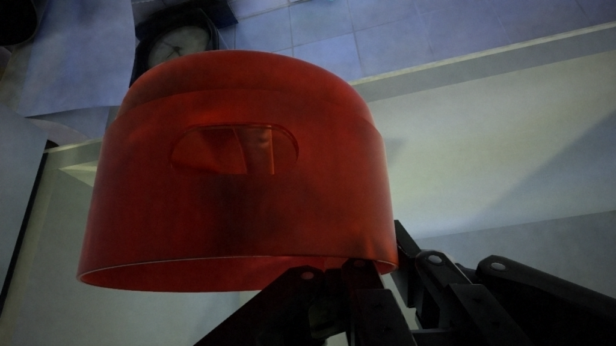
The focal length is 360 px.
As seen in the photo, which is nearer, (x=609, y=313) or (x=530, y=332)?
(x=609, y=313)

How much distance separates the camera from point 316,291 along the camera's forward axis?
0.364ft

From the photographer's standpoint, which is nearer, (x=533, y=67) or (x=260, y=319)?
(x=260, y=319)

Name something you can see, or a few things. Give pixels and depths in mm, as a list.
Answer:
- red container [289, 193]: 100 mm

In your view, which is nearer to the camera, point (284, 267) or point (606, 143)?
point (284, 267)

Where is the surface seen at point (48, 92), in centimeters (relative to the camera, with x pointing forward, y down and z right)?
(51.4, -11.5, -37.2)

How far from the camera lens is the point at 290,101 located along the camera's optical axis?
0.366ft

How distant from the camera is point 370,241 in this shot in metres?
0.11

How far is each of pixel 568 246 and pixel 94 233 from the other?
1.516ft

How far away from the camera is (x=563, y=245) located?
0.40 m

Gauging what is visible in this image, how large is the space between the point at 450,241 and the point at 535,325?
332 millimetres

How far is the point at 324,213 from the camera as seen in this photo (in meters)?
0.10

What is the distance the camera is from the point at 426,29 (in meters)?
0.59

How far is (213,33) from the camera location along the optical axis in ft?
1.99

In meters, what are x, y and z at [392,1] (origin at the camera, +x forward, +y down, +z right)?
(0.636, -0.304, 0.150)

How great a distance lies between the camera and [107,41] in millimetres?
552

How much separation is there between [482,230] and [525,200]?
8.7 cm

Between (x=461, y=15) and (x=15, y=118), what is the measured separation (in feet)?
1.99
